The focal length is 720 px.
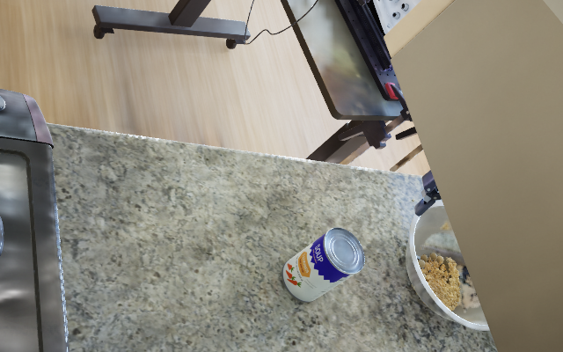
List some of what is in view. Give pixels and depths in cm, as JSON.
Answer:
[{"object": "beige panel", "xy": [420, 15], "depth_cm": 45.9}, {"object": "soup can", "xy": [303, 280], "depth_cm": 108.1}]

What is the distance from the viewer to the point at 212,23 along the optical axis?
8.434 ft

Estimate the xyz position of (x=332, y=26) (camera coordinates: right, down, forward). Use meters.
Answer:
(0.115, -0.338, 1.639)

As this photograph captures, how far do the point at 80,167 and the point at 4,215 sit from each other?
0.461 ft

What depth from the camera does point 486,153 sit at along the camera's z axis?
40.6 centimetres

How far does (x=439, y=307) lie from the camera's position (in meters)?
1.214

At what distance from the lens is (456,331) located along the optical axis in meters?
1.284

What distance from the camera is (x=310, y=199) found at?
1243mm

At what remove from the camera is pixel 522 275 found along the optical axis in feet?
1.246

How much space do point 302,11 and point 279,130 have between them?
106.0 cm

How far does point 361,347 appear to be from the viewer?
1138mm

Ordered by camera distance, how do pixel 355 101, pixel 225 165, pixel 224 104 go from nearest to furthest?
pixel 225 165 < pixel 355 101 < pixel 224 104

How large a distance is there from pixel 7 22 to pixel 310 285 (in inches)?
60.70

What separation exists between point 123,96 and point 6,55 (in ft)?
1.202

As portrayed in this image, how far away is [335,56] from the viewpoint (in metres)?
1.587

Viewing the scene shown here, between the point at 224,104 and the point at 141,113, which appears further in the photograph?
the point at 224,104

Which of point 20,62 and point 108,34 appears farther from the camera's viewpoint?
point 108,34

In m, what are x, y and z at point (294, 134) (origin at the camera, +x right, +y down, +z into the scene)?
(0.047, -0.155, 2.679)
